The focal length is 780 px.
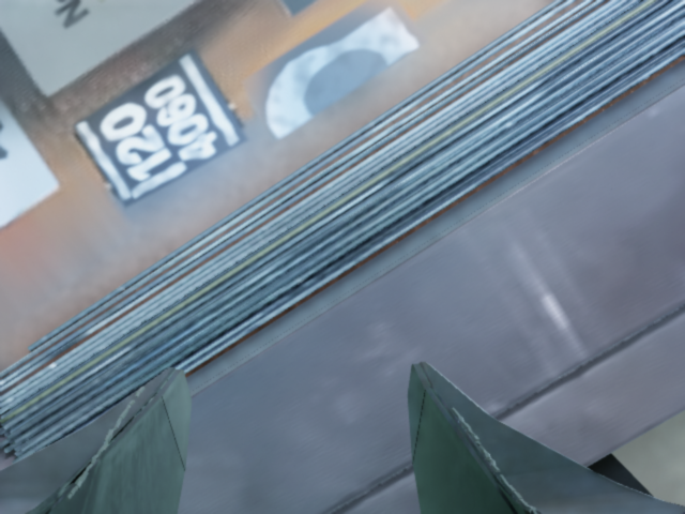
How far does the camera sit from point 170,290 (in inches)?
12.55

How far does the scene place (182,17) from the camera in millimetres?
310

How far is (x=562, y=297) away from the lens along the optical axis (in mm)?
274

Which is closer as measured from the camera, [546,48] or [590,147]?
[590,147]

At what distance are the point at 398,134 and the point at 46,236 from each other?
0.151 m

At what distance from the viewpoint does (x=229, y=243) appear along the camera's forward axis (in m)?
0.319

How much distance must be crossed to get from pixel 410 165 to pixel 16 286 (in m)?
0.170

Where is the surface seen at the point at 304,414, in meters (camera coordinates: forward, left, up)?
(0.278, 0.014, -0.057)

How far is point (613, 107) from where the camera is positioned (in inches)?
12.18

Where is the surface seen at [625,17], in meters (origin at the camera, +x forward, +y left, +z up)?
(0.307, -0.112, 0.095)

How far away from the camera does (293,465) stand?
280 millimetres

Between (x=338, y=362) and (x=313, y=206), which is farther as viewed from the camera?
(x=313, y=206)

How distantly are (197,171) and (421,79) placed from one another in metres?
0.099

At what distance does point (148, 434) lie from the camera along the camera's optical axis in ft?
0.384

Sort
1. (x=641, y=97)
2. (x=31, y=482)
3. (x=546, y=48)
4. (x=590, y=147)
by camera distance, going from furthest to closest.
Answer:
(x=546, y=48) → (x=641, y=97) → (x=590, y=147) → (x=31, y=482)

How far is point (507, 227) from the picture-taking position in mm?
271

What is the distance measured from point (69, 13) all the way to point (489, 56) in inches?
6.65
